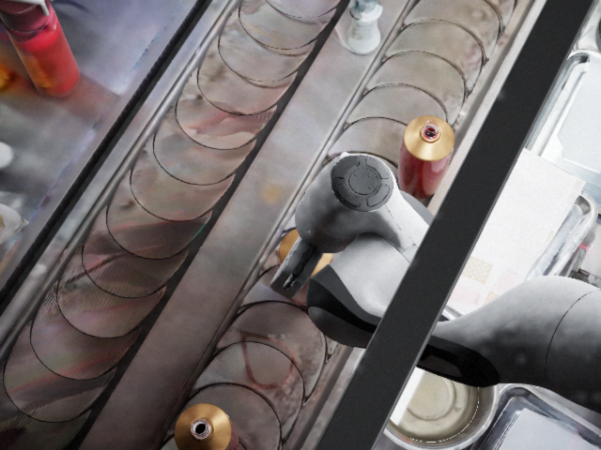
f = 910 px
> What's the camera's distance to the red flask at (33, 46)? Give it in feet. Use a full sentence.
The red flask at (33, 46) has a depth from the camera of 4.9 ft.
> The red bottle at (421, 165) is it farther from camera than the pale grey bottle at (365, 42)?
No
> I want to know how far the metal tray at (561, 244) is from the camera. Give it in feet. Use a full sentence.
Relative to the camera, the metal tray at (561, 244) sits at a depth of 4.9 ft.
